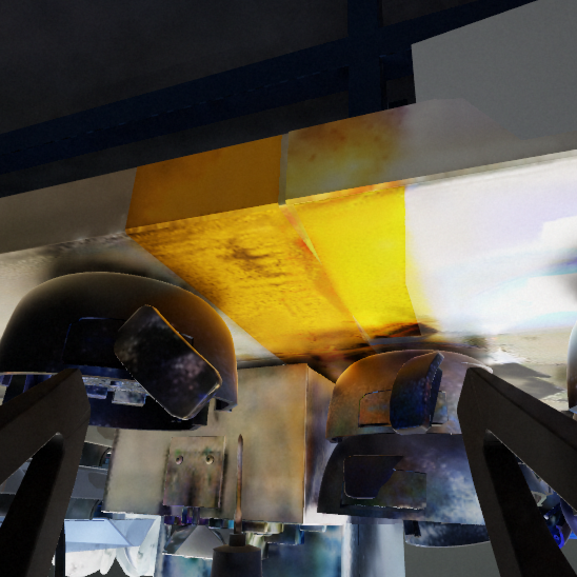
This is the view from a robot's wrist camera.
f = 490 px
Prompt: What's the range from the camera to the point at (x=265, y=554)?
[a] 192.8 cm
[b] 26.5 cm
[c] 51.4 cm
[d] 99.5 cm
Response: [b]

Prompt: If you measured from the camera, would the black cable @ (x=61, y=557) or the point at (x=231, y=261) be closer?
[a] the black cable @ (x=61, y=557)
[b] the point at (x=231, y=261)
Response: [b]

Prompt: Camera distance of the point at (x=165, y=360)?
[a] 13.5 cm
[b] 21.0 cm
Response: [a]

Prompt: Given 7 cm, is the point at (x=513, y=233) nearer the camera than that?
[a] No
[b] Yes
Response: [a]

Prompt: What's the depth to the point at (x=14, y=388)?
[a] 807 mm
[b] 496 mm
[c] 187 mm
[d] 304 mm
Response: [c]

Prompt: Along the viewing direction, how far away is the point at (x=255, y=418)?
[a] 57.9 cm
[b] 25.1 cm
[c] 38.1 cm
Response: [b]

